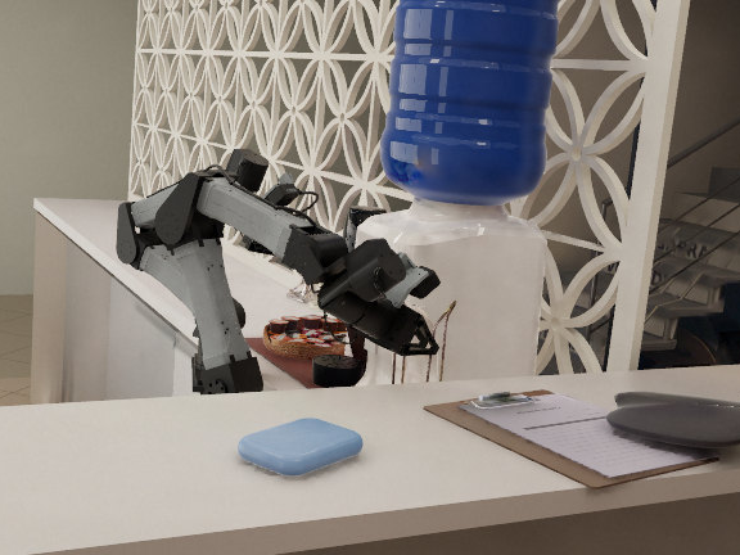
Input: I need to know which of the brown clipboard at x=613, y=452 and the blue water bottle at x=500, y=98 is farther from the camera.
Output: The blue water bottle is the farther one.
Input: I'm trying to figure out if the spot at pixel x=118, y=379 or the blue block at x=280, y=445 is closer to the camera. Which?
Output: I'd say the blue block at x=280, y=445.
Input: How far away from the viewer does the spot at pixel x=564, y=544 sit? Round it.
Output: The spot at pixel x=564, y=544 sits about 174 centimetres away.
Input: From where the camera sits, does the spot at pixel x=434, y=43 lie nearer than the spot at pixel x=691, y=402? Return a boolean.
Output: False
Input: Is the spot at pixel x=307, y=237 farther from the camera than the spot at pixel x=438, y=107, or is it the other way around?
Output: The spot at pixel x=438, y=107 is the farther one.
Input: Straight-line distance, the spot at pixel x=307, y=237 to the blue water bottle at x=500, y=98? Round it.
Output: About 44 centimetres, straight-line.
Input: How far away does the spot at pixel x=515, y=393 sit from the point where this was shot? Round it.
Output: About 153 centimetres from the camera.
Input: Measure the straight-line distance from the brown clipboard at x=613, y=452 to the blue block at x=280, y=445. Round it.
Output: Somewhere around 43 centimetres.
